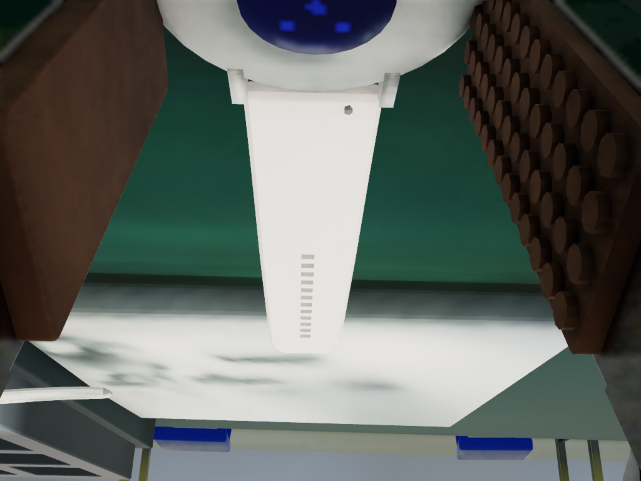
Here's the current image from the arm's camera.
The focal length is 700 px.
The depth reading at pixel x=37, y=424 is 44.1 centimetres.
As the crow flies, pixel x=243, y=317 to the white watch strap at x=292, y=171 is 21.7 centimetres.
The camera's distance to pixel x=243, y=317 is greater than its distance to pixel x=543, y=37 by 26.8 centimetres.
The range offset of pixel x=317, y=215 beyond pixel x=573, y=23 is 7.6 centimetres.
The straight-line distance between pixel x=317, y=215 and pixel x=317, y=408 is 44.9 centimetres.
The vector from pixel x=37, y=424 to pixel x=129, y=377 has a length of 6.2 centimetres.
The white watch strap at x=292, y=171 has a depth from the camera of 12.6 centimetres.
